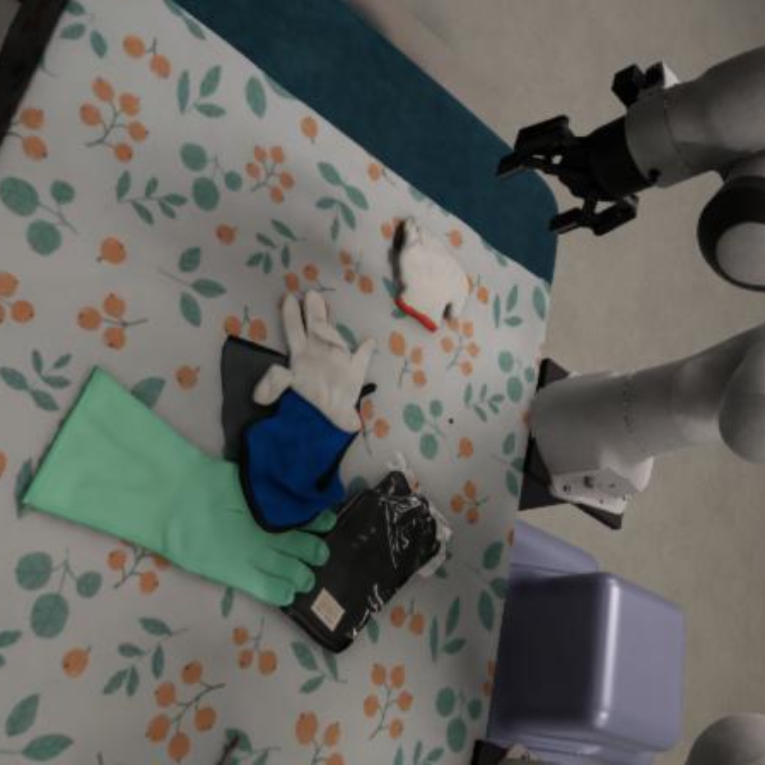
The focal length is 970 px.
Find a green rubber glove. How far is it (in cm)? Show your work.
Position in the image: (127, 444)
Edge pixels: (56, 432), (314, 575)
Size in the image = sqrt((314 - 56)^2 + (575 - 432)^2) = 295 px
True size: about 27.4 cm
Distance from the camera = focal length * true size / size in the image = 970 * 27.4 / 295 = 90.1 cm
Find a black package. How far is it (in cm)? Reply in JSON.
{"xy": [376, 530], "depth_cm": 103.7}
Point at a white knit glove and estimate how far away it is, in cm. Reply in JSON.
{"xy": [448, 286], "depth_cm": 120.5}
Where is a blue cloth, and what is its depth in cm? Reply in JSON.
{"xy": [277, 478], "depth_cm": 95.6}
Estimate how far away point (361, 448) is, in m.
1.06
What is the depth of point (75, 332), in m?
0.85
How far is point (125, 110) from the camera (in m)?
0.94
